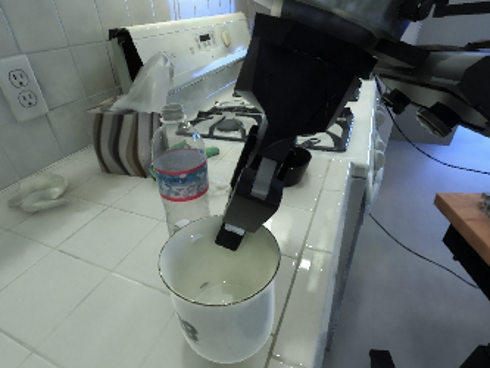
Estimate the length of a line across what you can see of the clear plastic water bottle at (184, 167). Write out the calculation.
Real size ≈ 6.0 cm
Opposite edges: (154, 172), (207, 165)
Apparent size = √((207 - 154)² + (172 - 165)²) = 53 px
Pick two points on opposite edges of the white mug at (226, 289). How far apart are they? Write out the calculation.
Real size ≈ 7.9 cm
Opposite edges: (163, 282), (273, 295)
Apparent size = √((273 - 163)² + (295 - 282)²) = 111 px
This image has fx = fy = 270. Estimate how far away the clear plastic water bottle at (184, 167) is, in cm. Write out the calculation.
Distance = focal length · real size / apparent size = 270 · 6.0 / 53 = 30.6 cm
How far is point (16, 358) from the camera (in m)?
0.276
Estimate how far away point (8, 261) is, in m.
0.387
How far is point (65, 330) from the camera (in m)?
0.298
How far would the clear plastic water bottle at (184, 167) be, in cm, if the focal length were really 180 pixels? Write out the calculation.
Distance = focal length · real size / apparent size = 180 · 6.0 / 53 = 20.4 cm
